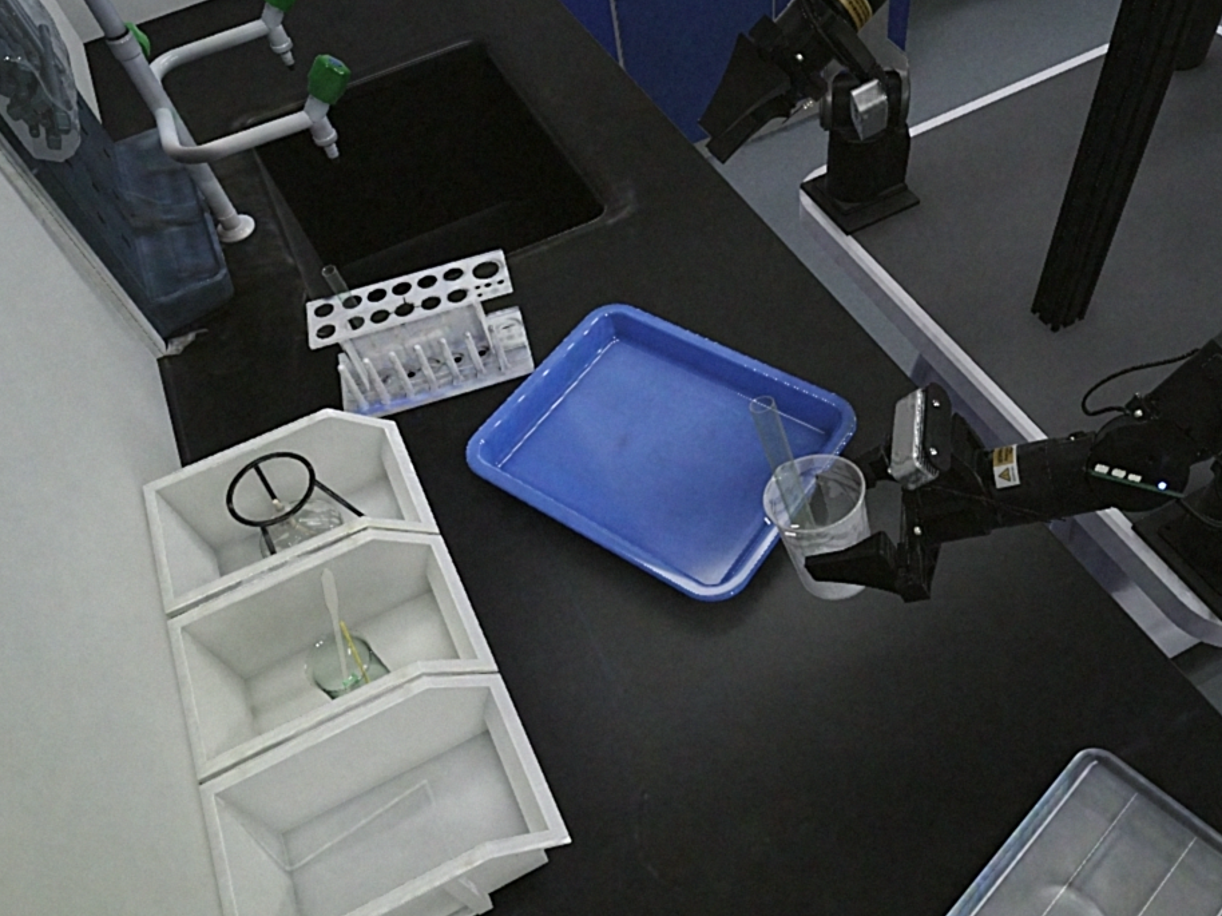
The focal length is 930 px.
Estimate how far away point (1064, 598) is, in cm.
84.7
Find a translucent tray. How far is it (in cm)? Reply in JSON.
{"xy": [1072, 900], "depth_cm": 70.7}
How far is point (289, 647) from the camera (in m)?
0.889
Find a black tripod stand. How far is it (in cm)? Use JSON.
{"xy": [264, 528], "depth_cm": 84.0}
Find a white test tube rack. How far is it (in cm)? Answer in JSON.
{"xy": [360, 367], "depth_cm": 106.8}
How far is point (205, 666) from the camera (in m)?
0.817
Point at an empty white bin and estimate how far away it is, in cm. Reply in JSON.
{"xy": [301, 864], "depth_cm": 78.7}
